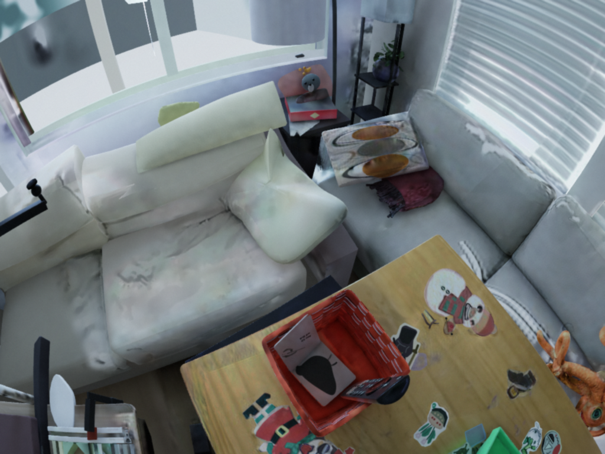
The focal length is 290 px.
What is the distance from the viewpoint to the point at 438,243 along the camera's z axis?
1.662ft

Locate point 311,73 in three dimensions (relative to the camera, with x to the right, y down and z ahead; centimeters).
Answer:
(4.9, -87.9, 152.1)

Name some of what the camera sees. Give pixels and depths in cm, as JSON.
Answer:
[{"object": "lamp", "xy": [396, 15], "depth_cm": 123.9}, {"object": "patterned cushion", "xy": [361, 152], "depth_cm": 125.2}, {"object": "potted plant", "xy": [383, 64], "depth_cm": 153.9}, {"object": "pale green pillow", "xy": [264, 103], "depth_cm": 121.9}, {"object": "red scarf", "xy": [412, 187], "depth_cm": 130.3}]

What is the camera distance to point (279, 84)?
1.491 m

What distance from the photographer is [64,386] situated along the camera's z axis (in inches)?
19.86

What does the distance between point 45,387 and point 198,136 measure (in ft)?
3.598

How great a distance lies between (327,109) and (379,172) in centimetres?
48.0

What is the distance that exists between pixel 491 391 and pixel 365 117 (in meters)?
1.792

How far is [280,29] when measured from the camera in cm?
102.7

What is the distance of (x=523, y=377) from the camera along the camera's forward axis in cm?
33.6

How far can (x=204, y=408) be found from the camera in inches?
13.05

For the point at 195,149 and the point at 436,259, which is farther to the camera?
the point at 195,149

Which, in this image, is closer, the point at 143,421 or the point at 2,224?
the point at 2,224

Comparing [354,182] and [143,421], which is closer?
[143,421]

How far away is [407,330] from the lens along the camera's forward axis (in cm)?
40.5

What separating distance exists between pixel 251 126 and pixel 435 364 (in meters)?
1.137

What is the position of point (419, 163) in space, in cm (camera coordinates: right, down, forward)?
(56.8, -30.8, 131.9)

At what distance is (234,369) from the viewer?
370 millimetres
